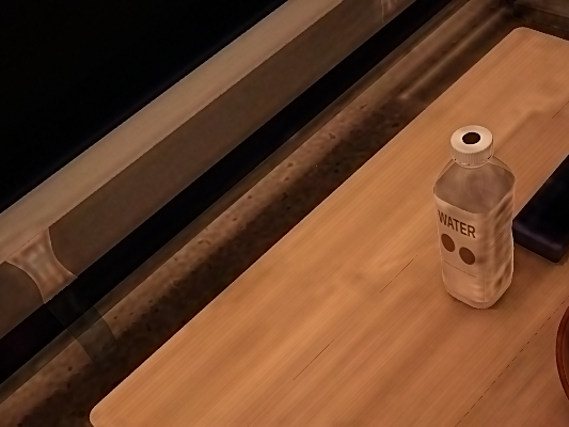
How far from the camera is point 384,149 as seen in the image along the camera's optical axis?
88.1cm

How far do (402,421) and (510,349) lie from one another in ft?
0.429

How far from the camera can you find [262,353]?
71.9cm

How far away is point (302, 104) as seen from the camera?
157.2 centimetres

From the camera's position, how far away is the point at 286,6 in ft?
3.949

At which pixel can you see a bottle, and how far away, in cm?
[478,273], 64.1 cm

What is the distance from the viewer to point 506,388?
0.636 meters

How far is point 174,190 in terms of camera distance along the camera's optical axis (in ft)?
3.615

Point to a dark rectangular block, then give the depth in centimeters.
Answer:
(530, 230), 71.5 centimeters

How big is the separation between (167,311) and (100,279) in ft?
0.519

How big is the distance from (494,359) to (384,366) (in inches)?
4.27

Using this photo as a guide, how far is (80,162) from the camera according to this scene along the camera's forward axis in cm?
103.9

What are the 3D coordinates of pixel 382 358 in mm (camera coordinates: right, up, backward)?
(102, -151, -685)

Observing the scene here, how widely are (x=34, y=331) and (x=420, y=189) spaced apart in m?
0.879

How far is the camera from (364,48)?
163.9 cm

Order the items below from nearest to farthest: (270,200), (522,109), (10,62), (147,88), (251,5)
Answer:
1. (522,109)
2. (10,62)
3. (147,88)
4. (251,5)
5. (270,200)

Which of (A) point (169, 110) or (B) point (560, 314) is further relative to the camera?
(A) point (169, 110)

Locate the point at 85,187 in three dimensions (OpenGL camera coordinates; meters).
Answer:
(-0.305, 0.040, -0.997)

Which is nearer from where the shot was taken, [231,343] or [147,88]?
[231,343]
